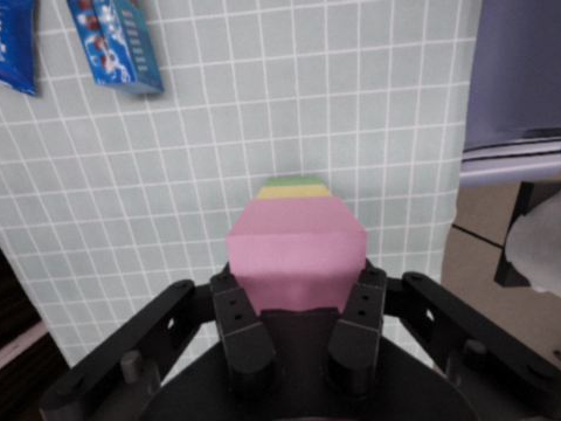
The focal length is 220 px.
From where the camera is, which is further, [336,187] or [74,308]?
[74,308]

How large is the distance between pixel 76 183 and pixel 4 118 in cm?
11.0

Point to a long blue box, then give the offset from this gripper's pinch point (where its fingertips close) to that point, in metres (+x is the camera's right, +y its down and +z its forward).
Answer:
(118, 69), offset (-0.178, -0.181, 0.082)

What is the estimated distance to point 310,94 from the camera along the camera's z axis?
0.918 feet

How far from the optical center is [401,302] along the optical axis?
100mm

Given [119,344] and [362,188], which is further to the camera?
[362,188]

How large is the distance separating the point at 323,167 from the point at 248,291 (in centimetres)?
23.2

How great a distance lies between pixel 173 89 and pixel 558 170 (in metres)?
1.011

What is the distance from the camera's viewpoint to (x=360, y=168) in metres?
0.307

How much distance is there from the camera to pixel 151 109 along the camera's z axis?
0.969ft

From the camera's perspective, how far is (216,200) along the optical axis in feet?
1.089

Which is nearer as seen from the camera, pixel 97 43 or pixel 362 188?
pixel 97 43

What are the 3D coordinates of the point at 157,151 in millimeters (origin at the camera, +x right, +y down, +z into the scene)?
(-169, -83, 313)

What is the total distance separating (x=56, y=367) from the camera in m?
0.641

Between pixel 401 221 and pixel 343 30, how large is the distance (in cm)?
26.7

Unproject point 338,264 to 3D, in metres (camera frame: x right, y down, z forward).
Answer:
(0.030, 0.028, 0.111)

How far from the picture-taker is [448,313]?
7.6 cm

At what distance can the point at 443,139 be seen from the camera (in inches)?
11.35
